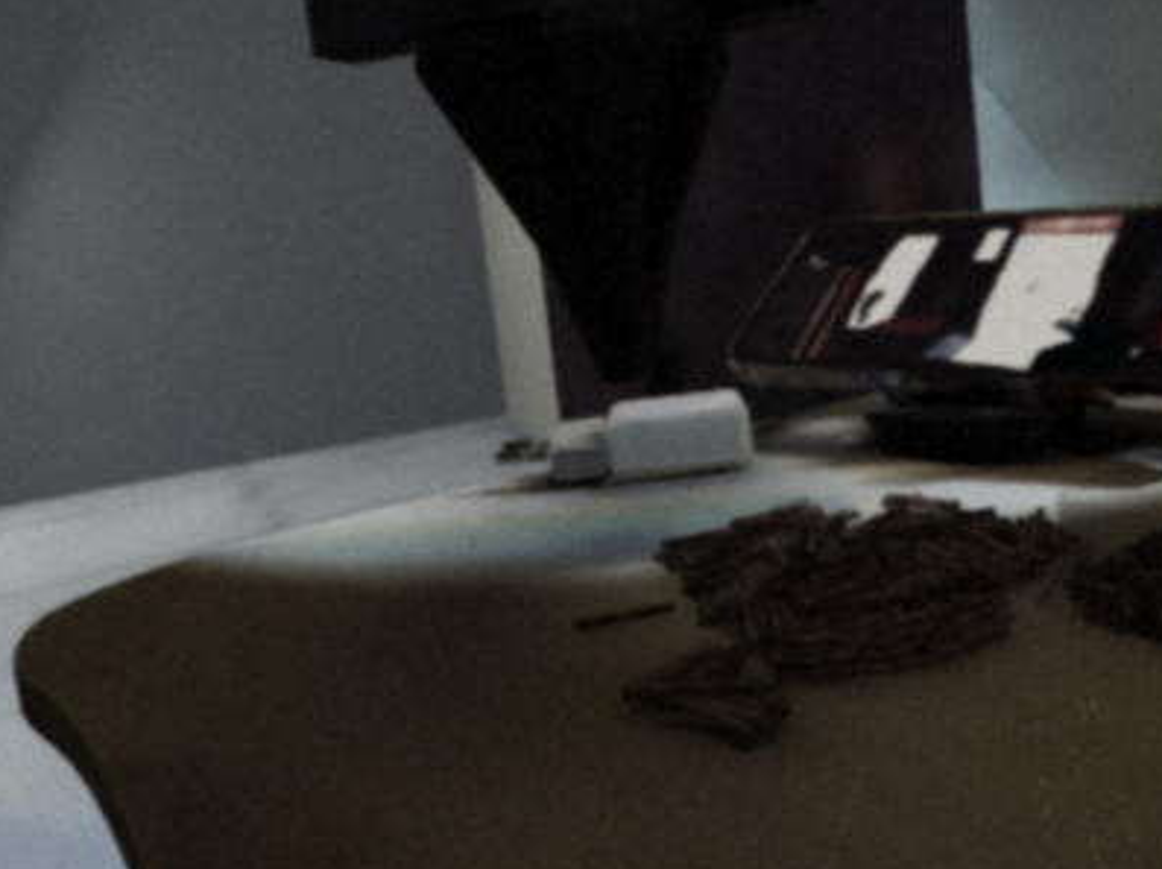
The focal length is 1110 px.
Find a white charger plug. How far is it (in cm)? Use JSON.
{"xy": [677, 437], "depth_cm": 33.4}
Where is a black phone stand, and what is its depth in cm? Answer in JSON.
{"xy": [955, 422], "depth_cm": 30.6}
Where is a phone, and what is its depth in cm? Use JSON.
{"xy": [1154, 264], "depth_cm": 31.1}
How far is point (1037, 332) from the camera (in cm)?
31.1
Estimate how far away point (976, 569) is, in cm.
21.0
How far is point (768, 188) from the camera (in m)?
0.712
